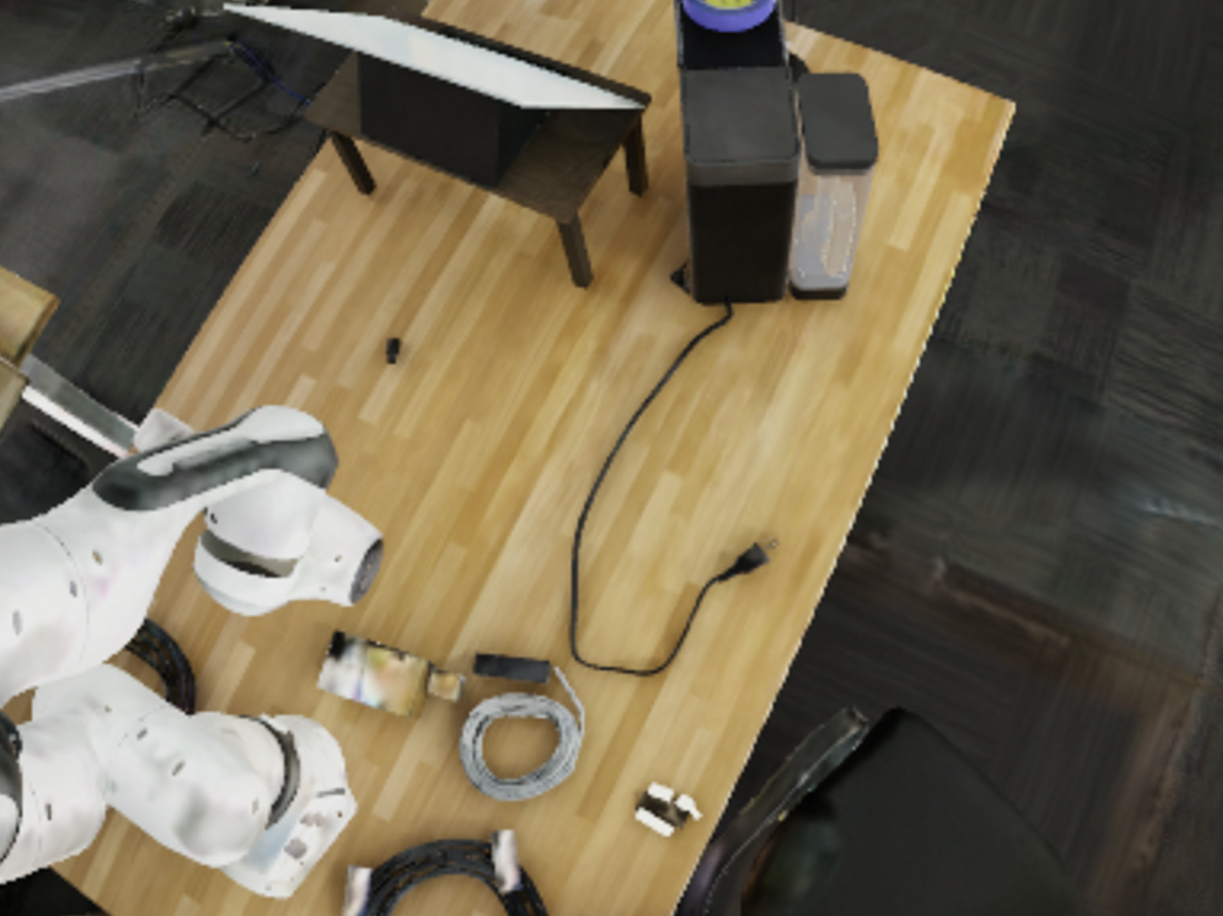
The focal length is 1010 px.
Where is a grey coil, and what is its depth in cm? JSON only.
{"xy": [480, 780], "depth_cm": 108.4}
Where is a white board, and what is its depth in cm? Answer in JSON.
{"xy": [480, 97], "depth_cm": 104.7}
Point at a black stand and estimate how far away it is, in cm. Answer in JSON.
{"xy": [560, 183], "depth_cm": 112.5}
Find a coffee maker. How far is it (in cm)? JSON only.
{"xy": [755, 186], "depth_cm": 102.3}
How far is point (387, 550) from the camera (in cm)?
120.2
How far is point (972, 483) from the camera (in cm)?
193.3
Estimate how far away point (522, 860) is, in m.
1.071
